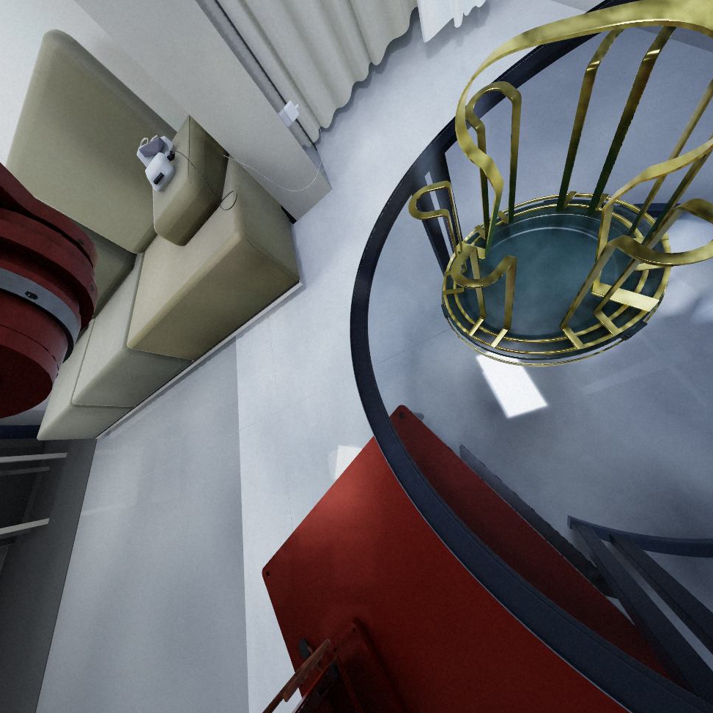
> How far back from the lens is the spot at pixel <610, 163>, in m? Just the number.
0.182
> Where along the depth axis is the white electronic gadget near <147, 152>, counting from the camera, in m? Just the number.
0.938
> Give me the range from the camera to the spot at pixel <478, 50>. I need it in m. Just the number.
0.955
